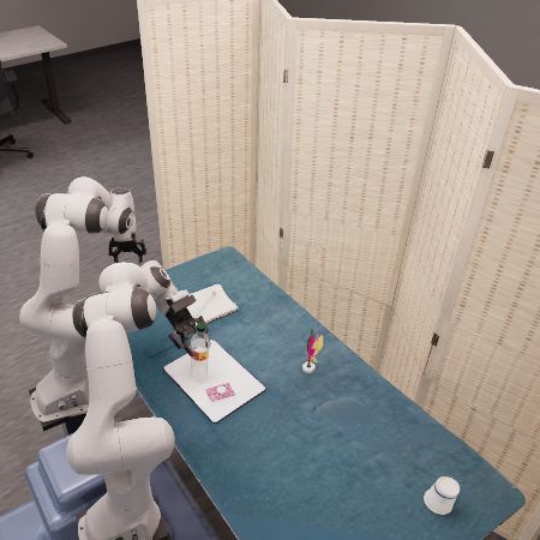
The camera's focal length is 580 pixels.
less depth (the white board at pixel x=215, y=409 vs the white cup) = The white cup
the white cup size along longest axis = 0.11 meters
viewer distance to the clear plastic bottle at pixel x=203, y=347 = 1.87 meters
